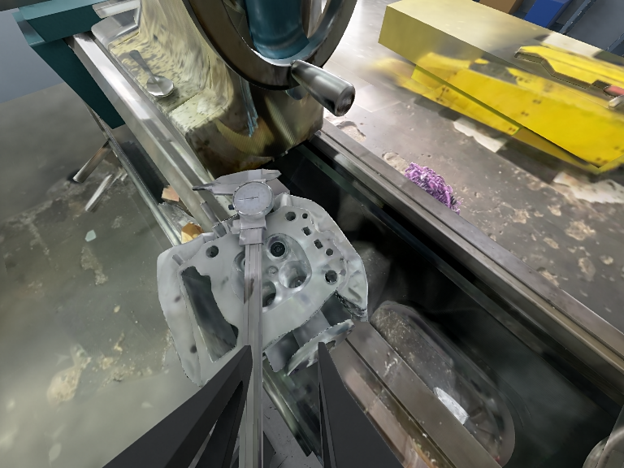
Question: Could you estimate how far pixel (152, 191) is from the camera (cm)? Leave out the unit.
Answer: 91.9

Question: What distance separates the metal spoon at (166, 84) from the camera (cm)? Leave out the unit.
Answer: 28.5

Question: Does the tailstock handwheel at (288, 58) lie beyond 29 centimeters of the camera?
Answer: nope

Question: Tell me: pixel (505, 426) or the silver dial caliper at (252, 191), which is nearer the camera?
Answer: silver dial caliper at (252, 191)

